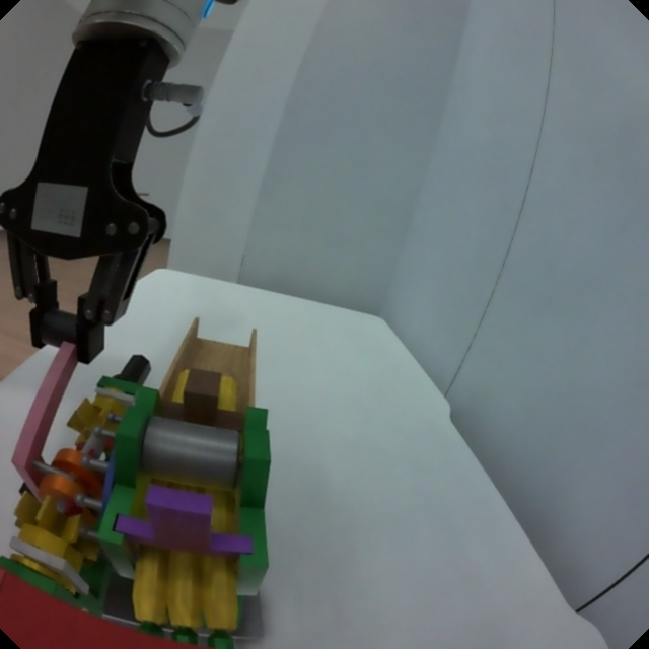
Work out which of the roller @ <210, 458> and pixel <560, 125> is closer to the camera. The roller @ <210, 458>.
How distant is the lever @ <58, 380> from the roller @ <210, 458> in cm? 8 cm.
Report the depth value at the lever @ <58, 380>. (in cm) 10 cm.
